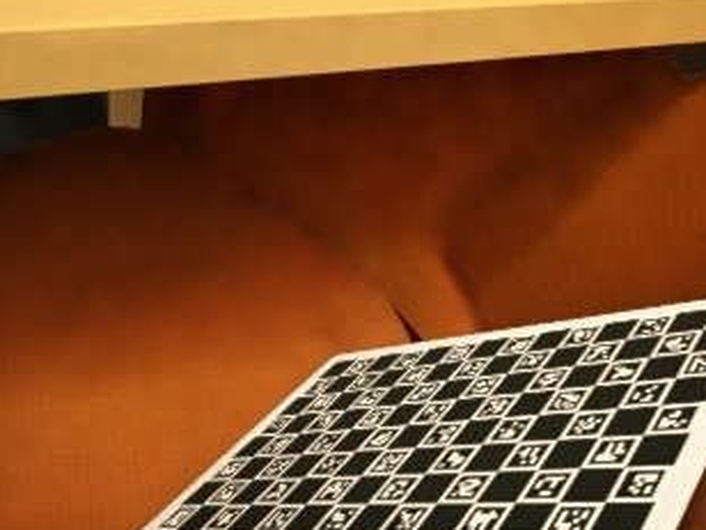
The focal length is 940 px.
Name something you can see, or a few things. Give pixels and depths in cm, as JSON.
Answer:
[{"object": "chequered calibration board", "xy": [388, 482], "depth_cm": 42.9}]

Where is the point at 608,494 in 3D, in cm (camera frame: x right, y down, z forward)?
(9.3, 8.3, 34.0)

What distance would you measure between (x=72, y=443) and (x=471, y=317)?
0.885ft

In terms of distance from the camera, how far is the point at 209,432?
22.65 inches

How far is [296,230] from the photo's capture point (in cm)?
71.3

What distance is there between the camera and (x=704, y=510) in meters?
0.311

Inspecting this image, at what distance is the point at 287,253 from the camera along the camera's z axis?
68.8 cm

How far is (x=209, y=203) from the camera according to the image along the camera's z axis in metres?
0.713

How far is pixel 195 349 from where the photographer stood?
1.995 feet

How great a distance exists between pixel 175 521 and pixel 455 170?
0.293 metres

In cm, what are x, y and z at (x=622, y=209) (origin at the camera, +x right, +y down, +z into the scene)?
(16.0, -3.3, 54.2)

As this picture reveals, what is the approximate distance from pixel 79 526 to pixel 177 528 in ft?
0.199

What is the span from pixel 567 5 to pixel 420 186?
29.0cm

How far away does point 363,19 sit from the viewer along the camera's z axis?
35.8 centimetres

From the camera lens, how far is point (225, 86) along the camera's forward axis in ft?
2.482
